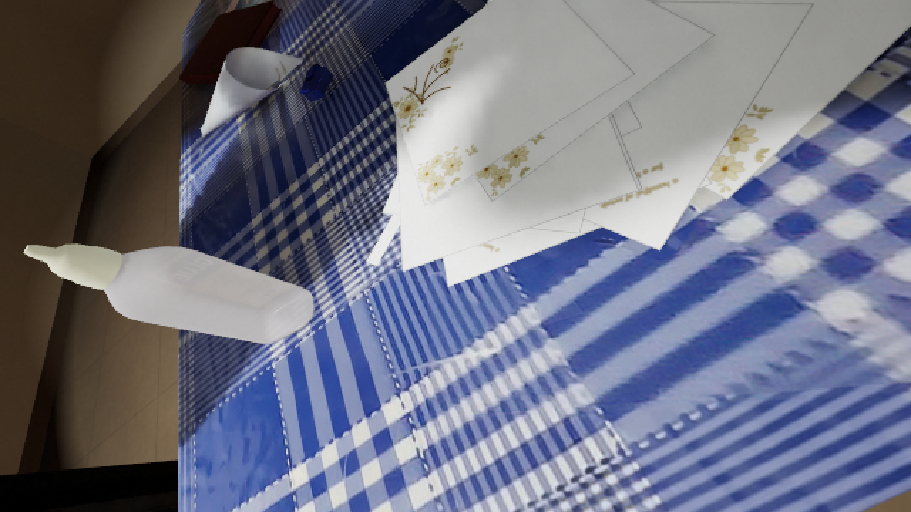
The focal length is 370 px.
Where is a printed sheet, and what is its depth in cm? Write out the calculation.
Location: (537, 59)
Endpoints: (402, 138), (586, 23)
Span in pixels = sqrt((586 - 402)**2 + (138 - 23)**2) = 217 px
Physical span ~ 11.9 cm
Distance from the camera = focal length * physical span / span in pixels = 370 * 11.9 / 217 = 20.3 cm
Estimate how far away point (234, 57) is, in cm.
35.7
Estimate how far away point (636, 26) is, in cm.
18.1
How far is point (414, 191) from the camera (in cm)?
21.5
